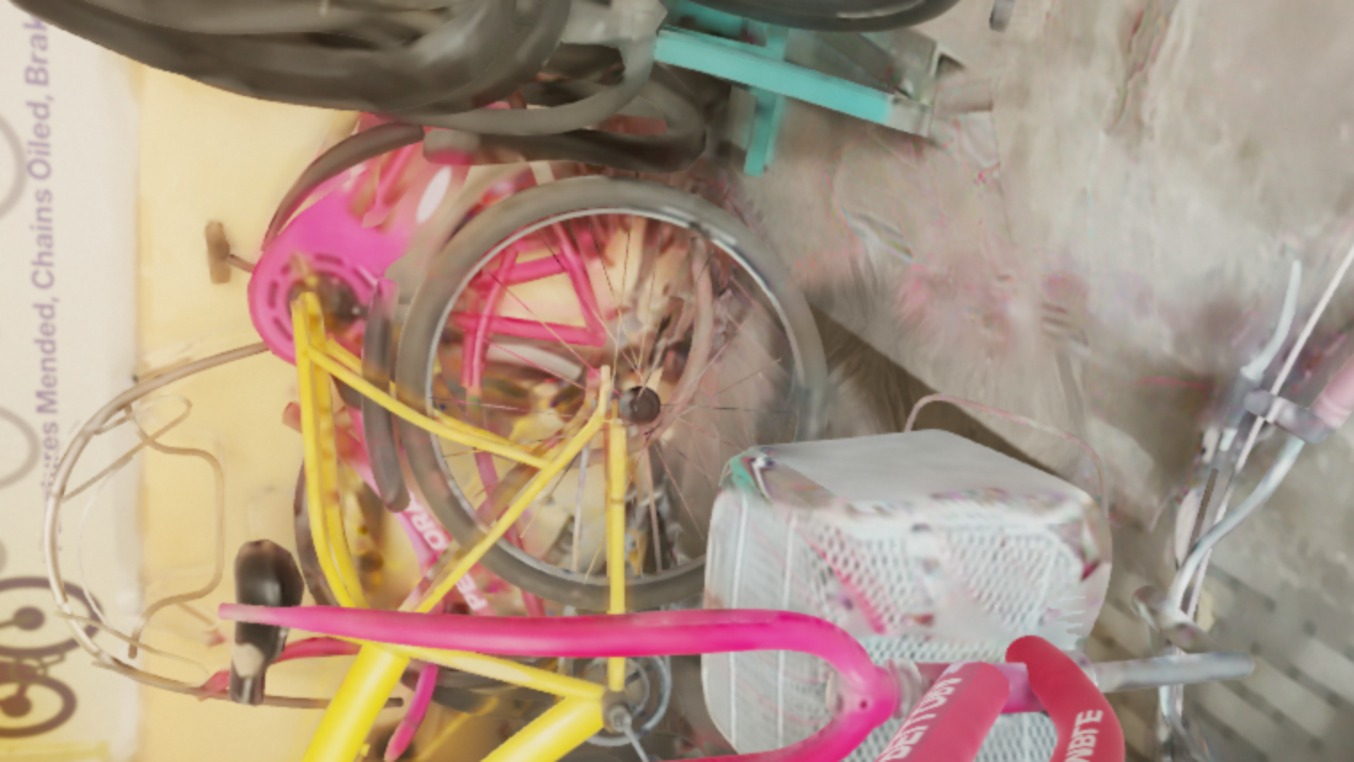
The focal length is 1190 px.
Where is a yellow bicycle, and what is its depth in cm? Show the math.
Pixel: (427, 422)
Edge pixels: (546, 183), (581, 608)
Size in pixels = sqrt((581 - 546)^2 + (608 - 183)^2) = 426 px
Real size ≈ 53.4 cm
Depth = focal length * real size / size in pixels = 1190 * 53.4 / 426 = 149.2 cm
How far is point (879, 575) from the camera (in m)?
0.754
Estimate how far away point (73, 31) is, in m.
1.247
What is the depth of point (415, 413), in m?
1.412
